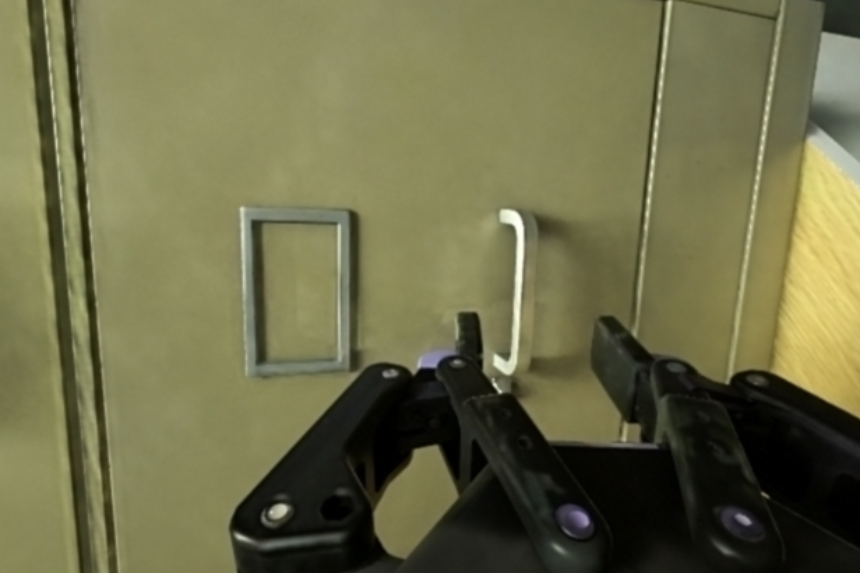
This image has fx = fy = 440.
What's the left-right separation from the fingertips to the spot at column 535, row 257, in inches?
right 0.5 inches
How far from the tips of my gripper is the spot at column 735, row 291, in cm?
22.4 centimetres
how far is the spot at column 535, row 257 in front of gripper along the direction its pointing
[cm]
6.9 centimetres
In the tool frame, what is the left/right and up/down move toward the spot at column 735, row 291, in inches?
right 6.7 inches / down 1.3 inches
